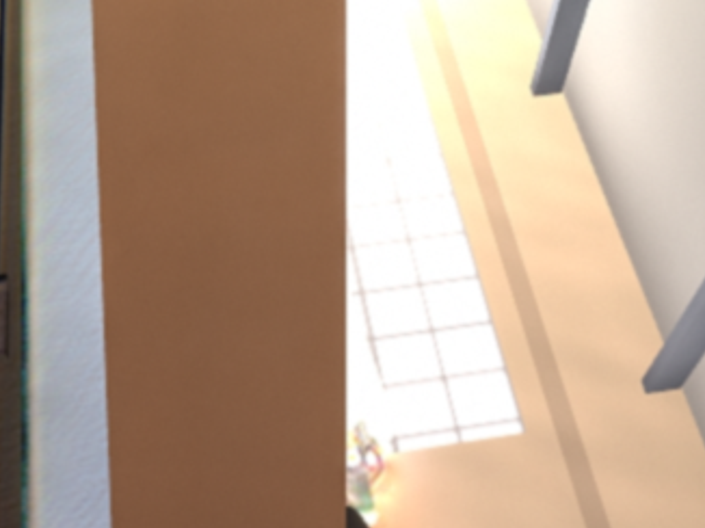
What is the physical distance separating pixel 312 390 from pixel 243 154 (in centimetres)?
1.9

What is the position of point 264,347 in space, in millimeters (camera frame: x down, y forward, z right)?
(6, 75, -7)

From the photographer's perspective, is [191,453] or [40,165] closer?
[191,453]

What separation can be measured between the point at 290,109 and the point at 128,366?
2.3cm

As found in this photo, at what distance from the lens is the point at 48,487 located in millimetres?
516

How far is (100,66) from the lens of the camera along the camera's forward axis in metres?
0.070

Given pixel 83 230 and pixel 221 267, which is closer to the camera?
pixel 221 267

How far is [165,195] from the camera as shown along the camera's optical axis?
7.2 centimetres

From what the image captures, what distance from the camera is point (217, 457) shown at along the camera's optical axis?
0.077 m

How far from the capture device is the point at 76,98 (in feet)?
2.164

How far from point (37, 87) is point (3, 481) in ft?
1.014

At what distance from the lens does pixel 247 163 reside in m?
0.072

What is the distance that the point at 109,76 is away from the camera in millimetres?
70

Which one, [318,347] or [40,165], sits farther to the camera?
[40,165]

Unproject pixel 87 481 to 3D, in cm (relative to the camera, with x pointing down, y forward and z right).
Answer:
(11.2, 51.8, -13.7)

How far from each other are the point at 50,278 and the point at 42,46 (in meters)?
0.194

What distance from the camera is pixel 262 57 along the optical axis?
0.070 meters

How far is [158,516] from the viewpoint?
0.077 meters

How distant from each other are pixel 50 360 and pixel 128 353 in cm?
50.6

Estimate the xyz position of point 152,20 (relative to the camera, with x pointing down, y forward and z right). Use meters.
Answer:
(-0.017, 0.069, -0.014)

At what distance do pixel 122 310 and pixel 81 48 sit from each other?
2.143 ft
